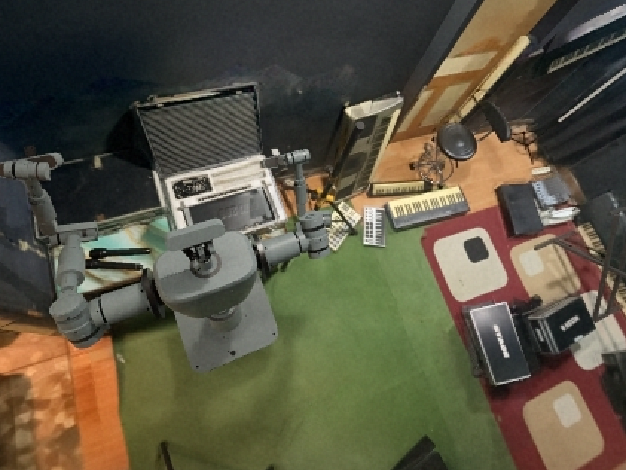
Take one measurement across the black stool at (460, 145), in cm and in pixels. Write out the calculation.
Actual size ≈ 33.0 cm
Edge pixels: (444, 123), (470, 159)
Apparent size = √((470 - 444)² + (159 - 123)²) = 44 px
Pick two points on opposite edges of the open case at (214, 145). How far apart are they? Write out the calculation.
Actual size ≈ 52.6 cm
Edge pixels: (157, 166), (259, 130)
Apparent size = √((259 - 157)² + (166 - 130)²) = 108 px
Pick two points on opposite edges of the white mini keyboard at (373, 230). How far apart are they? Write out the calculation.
Actual size ≈ 31.4 cm
Edge pixels: (373, 208), (373, 246)
Apparent size = 246 - 208 = 38 px
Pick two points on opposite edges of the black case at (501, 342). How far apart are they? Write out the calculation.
Actual size ≈ 28.7 cm
Edge pixels: (479, 350), (517, 337)
Apparent size = √((517 - 479)² + (350 - 337)²) = 40 px
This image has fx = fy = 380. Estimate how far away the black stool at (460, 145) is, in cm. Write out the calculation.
Distance from the camera = focal length × actual size / apparent size = 380 × 33.0 / 44 = 285.0 cm
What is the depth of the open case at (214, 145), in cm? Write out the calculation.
Distance from the camera = focal length × actual size / apparent size = 380 × 52.6 / 108 = 185.1 cm
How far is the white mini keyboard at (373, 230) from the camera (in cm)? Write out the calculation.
Distance from the camera = focal length × actual size / apparent size = 380 × 31.4 / 38 = 314.0 cm
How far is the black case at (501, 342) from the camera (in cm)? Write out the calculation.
Distance from the camera = focal length × actual size / apparent size = 380 × 28.7 / 40 = 272.6 cm
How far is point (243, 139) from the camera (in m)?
1.932
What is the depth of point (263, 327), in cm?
218.1
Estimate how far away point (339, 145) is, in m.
2.424
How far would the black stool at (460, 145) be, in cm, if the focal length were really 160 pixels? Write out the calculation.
Distance from the camera = focal length × actual size / apparent size = 160 × 33.0 / 44 = 120.0 cm
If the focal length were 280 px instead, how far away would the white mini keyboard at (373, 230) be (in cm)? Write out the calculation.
Distance from the camera = focal length × actual size / apparent size = 280 × 31.4 / 38 = 231.4 cm
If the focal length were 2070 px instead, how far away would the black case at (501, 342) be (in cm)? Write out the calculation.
Distance from the camera = focal length × actual size / apparent size = 2070 × 28.7 / 40 = 1485.2 cm
